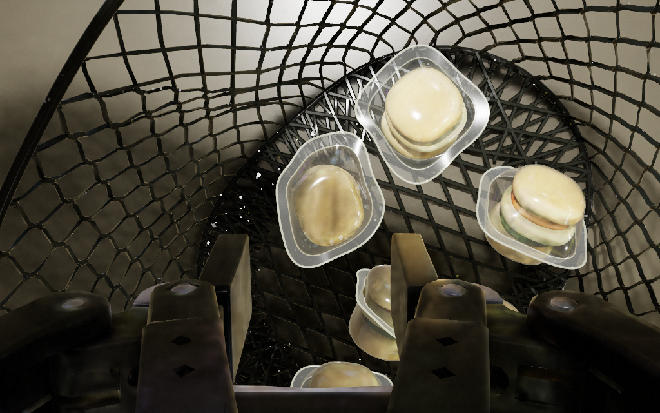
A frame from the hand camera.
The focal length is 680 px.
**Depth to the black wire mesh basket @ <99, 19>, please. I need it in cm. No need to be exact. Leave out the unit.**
14

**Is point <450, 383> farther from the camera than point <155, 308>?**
nope

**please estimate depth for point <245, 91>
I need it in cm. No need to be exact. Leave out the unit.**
20

